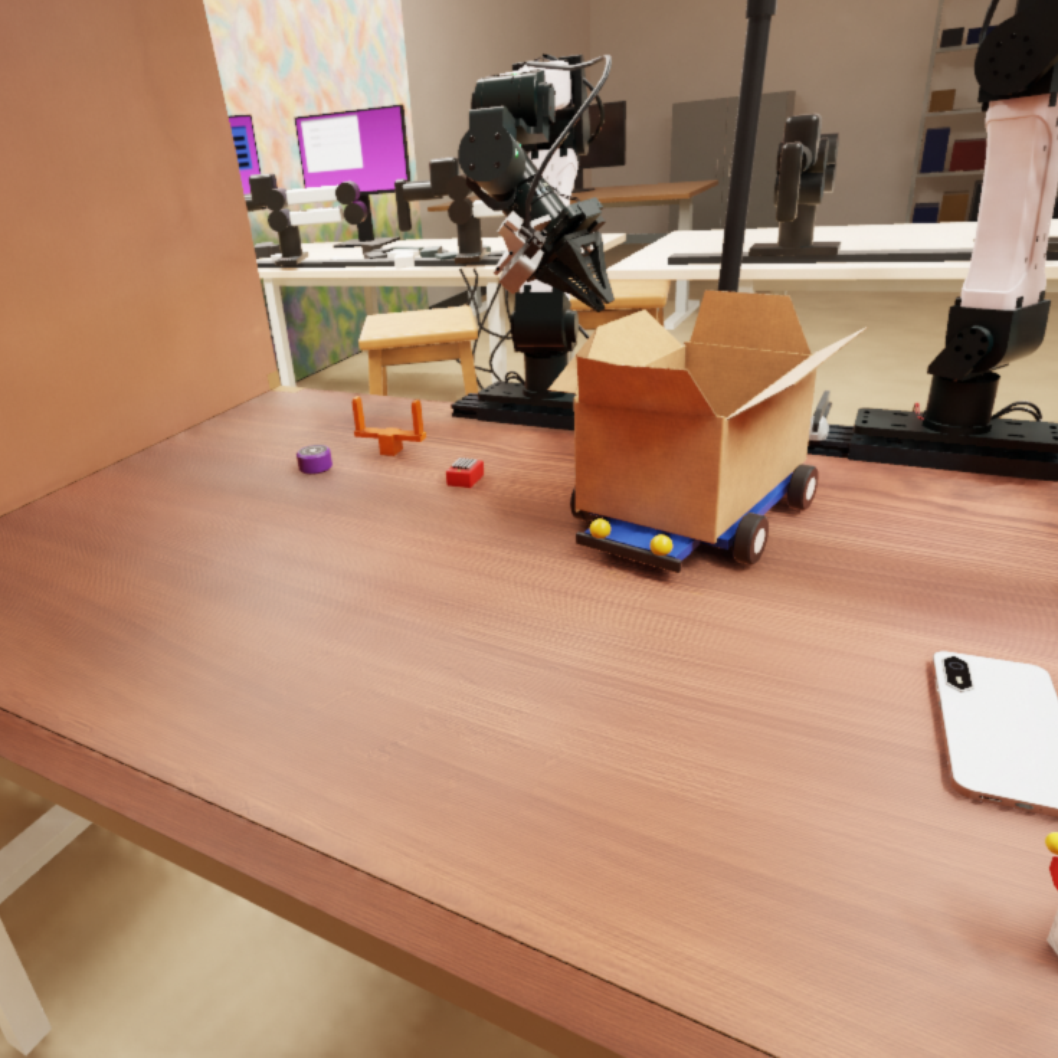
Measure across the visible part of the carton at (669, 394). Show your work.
True span ≈ 27.8 cm
Edges: (578, 352), (805, 458)
Span in pixels = sqrt((805 - 578)^2 + (458 - 352)^2) = 251 px
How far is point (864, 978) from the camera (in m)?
0.387
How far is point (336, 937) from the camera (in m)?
0.454
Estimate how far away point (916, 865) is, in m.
0.440
